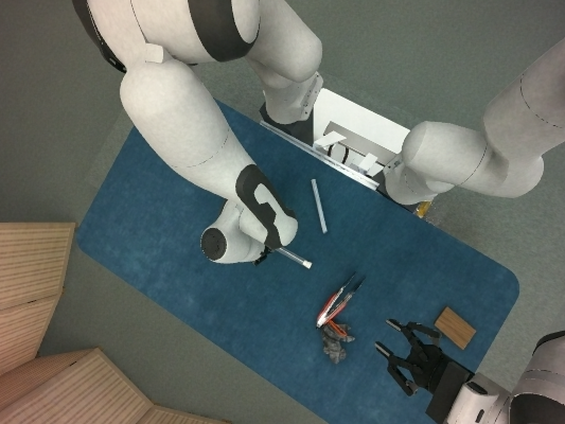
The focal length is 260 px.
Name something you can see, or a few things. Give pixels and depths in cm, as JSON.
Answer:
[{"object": "grey knitted glove", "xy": [328, 331], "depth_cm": 83.4}, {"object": "wooden board", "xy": [449, 317], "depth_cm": 80.2}]

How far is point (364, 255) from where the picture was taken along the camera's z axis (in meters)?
0.852

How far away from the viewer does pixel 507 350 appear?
145.1 centimetres

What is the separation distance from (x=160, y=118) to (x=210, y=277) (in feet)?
2.351

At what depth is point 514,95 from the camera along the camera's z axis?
13.32 inches

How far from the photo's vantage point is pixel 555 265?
1436 millimetres

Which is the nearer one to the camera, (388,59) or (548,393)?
(548,393)

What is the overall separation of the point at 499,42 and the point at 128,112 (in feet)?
6.993

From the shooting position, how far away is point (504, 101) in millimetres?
356

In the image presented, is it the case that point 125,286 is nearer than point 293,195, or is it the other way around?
point 293,195

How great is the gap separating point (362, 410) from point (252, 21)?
1.068 m

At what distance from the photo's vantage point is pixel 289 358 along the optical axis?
2.851 ft

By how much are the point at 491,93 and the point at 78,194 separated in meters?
2.759

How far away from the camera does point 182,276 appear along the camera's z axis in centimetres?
92.5

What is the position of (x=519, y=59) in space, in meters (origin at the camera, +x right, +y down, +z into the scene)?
(1.427, -0.911, 1.499)

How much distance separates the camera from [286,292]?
2.881 ft

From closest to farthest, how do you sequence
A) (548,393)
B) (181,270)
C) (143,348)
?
(548,393) → (181,270) → (143,348)

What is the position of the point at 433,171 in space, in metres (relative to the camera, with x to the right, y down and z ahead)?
(0.299, -0.080, 0.499)
